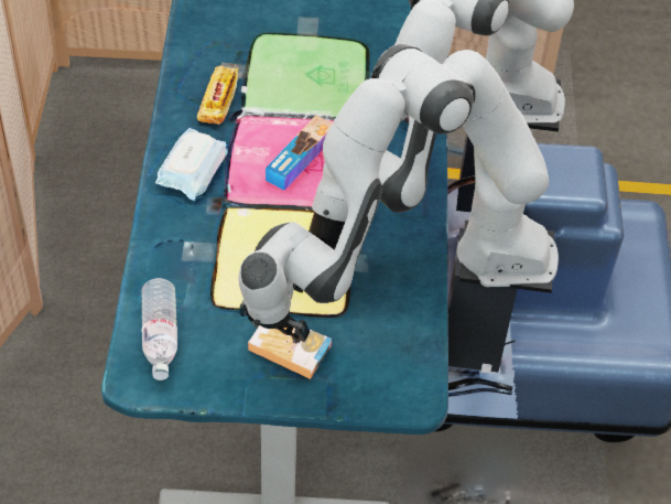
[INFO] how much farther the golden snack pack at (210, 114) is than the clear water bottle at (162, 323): 44 centimetres.
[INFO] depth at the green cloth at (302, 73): 346 centimetres.
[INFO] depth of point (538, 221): 322 centimetres.
